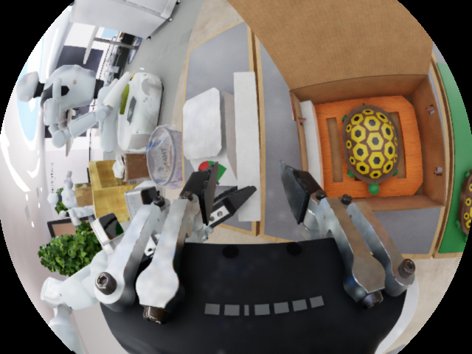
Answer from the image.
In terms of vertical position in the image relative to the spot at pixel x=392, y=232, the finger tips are further up.
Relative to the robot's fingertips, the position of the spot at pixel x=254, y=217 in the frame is lower.
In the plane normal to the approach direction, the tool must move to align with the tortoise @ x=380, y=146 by 19.3 cm to the right and 1.3 cm up.
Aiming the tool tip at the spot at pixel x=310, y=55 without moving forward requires 8.0 cm to the right and 11.6 cm up.
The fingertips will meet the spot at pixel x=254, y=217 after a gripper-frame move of 0.8 cm to the right, 6.5 cm down and 1.0 cm forward.
